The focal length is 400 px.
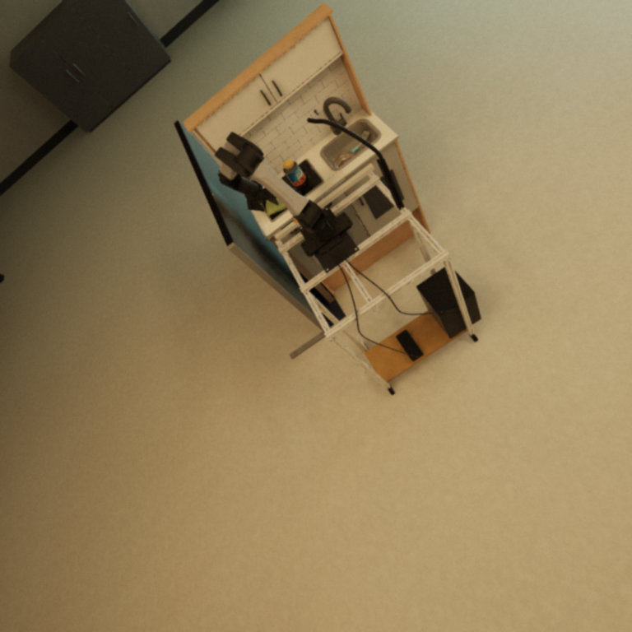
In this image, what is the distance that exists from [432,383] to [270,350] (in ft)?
3.035

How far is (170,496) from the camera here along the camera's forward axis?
7.189 ft

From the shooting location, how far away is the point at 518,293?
1810 mm

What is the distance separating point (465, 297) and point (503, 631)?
3.817ft

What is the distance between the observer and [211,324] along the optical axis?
258.1 cm

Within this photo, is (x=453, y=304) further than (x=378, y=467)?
No

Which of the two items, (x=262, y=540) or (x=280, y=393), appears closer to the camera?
(x=262, y=540)

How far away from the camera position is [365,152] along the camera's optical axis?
1.623 metres

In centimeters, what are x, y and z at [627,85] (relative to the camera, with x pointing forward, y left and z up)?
(198.2, -153.4, 113.7)

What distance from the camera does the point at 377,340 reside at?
2.023 metres

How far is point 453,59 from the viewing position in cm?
258.4

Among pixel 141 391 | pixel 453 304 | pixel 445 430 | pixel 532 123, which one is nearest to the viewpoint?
pixel 453 304

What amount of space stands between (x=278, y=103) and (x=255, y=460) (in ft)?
5.372

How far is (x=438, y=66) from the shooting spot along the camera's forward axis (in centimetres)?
262.0

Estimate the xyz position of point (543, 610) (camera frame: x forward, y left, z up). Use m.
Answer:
(1.352, -0.765, -0.988)

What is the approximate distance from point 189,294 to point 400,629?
86.56 inches

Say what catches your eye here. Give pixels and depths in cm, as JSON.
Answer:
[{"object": "cupboard door", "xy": [327, 48], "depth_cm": 144.1}]

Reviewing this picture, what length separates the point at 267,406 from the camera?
84.69 inches
